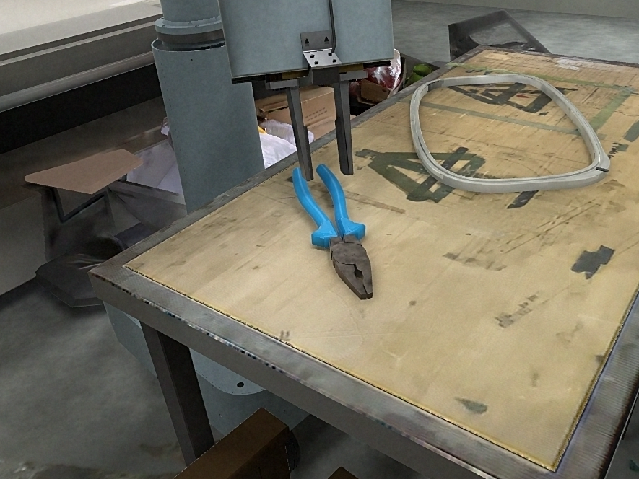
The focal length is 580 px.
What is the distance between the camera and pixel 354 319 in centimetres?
45.3

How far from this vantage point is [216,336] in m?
0.45

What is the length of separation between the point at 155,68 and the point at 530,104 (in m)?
1.83

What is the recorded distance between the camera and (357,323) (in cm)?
44.9

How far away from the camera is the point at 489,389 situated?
383 mm

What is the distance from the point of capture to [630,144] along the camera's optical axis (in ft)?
2.23

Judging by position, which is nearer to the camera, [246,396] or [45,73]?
[246,396]

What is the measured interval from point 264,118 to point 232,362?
1.77 meters

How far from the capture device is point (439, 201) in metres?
0.60

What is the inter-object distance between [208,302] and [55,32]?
87.6 cm

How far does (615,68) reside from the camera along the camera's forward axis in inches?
36.12

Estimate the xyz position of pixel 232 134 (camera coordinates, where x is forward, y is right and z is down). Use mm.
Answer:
(1047, -157, -189)

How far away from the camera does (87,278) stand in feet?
5.50

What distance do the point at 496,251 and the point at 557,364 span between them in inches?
5.60

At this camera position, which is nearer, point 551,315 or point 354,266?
point 551,315

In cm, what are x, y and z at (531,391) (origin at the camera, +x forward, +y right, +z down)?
(37.9, 14.1, 10.1)

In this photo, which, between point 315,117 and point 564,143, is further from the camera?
point 315,117
